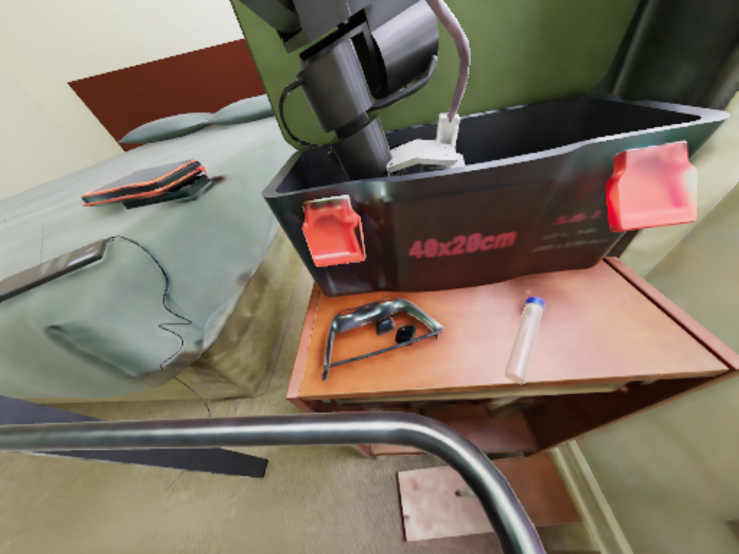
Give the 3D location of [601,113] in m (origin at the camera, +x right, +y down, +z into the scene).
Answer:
(0.270, -0.191, 0.257)

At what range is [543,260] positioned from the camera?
0.269 m

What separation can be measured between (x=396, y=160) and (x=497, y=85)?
18.4 cm

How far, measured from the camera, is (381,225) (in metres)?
0.227

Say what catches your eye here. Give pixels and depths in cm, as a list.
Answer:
- clear tube [521, 365]: 20.4 cm
- flat dark grey box [16, 286]: 38.2 cm

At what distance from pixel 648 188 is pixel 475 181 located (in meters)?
0.129

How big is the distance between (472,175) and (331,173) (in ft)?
0.760

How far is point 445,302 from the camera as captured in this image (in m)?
0.285

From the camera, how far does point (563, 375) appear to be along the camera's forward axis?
20.5 centimetres

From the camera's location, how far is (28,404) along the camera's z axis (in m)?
0.257

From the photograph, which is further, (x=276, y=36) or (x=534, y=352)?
(x=276, y=36)

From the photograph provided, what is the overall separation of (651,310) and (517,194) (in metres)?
0.205

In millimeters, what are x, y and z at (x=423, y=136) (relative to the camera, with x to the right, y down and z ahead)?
(76, -198, 311)

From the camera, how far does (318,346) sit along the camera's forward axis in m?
0.270

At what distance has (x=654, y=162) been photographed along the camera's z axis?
16.8cm

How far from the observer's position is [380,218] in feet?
0.723

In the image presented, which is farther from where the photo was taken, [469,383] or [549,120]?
[549,120]

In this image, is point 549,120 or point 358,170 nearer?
point 358,170
